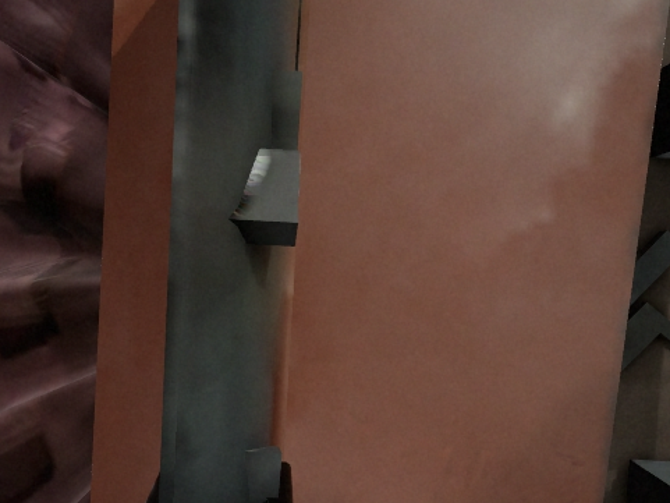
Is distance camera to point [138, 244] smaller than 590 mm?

Yes

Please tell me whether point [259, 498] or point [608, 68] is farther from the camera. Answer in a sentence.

Of point [259, 498] and point [608, 68], the camera is farther from point [608, 68].

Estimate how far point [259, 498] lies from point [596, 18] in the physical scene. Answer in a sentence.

The distance of point [596, 18] from point [259, 498] is about 463 mm.

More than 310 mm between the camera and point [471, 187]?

Yes

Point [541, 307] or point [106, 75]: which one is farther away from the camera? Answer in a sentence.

For point [541, 307] versus point [106, 75], the deeper object is point [106, 75].

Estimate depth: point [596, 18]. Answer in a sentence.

From the lens, point [596, 18] is about 465 mm away.

